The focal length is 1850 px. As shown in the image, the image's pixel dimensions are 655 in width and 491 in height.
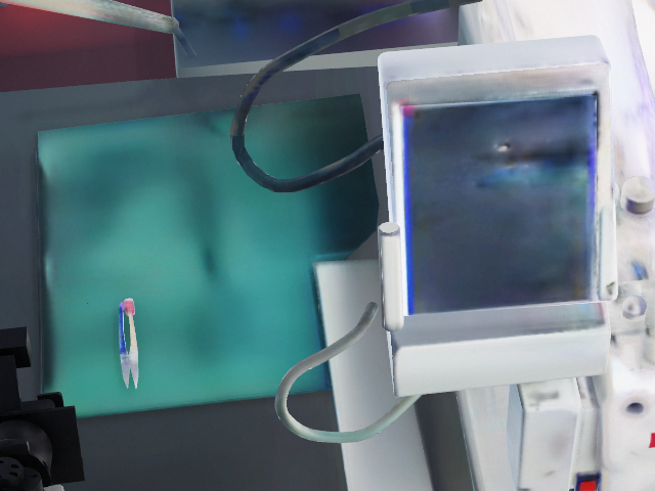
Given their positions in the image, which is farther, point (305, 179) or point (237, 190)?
point (237, 190)

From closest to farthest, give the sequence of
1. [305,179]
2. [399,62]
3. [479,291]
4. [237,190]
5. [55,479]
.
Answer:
1. [399,62]
2. [479,291]
3. [55,479]
4. [305,179]
5. [237,190]

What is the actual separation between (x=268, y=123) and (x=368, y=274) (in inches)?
9.51

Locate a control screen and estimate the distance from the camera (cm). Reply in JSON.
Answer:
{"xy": [503, 155], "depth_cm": 129.3}

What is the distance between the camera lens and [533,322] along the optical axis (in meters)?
1.369

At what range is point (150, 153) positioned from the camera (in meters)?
1.976

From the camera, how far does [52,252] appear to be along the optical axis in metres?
1.897

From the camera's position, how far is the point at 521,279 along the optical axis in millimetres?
1354

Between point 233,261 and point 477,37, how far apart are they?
1.102 ft

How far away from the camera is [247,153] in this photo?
6.163ft

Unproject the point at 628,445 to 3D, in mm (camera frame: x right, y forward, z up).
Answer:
(237, 1451, -157)

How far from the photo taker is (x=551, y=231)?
1332 mm

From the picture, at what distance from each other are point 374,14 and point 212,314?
1.110 feet

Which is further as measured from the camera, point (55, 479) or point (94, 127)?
point (94, 127)

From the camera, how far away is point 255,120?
2002mm

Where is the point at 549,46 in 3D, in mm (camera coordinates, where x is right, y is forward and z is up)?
(153, 1278, 138)

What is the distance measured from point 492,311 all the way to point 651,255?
184 millimetres

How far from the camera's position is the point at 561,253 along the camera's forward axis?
4.407ft

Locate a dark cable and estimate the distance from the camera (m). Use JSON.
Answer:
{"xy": [241, 121], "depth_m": 1.868}
